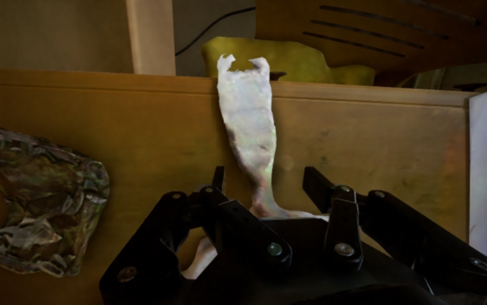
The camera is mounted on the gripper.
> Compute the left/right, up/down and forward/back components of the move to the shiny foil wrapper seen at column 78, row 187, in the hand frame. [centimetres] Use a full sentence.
Move the gripper 16.8 cm to the left, 1.3 cm down and 0.9 cm forward.
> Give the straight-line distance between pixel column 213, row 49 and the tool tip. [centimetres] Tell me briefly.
About 32.0 cm from pixel column 213, row 49.
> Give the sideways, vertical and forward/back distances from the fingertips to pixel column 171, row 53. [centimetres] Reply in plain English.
11.6 cm to the left, 12.1 cm up and 16.7 cm forward in the gripper frame.
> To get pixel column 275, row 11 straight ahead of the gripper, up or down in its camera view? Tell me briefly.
Up in the wrist-cam view.
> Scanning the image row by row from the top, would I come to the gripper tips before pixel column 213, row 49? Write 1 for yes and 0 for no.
0.
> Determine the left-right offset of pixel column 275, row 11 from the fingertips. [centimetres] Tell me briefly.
It's 4.5 cm to the right.
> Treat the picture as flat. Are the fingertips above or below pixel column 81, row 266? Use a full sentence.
In the picture, the fingertips are above pixel column 81, row 266.
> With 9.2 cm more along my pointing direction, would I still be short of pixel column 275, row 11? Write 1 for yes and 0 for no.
1
